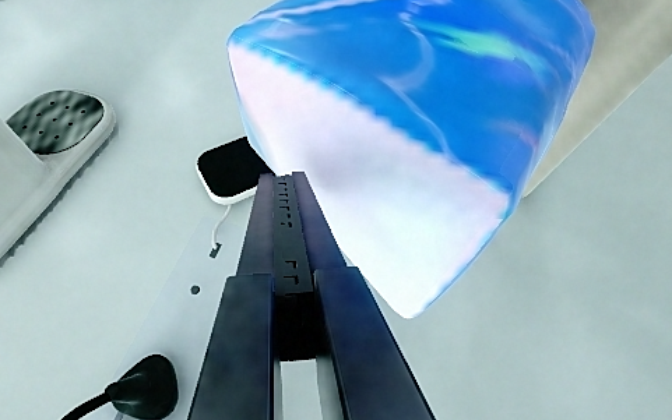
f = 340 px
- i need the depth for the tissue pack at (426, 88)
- I'd say 82 millimetres.
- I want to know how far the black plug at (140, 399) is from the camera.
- Roughly 181 millimetres from the viewpoint.
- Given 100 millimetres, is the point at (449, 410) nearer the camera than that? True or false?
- false
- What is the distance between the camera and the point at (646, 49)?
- Approximately 204 millimetres.
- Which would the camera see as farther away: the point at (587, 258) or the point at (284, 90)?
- The point at (587, 258).
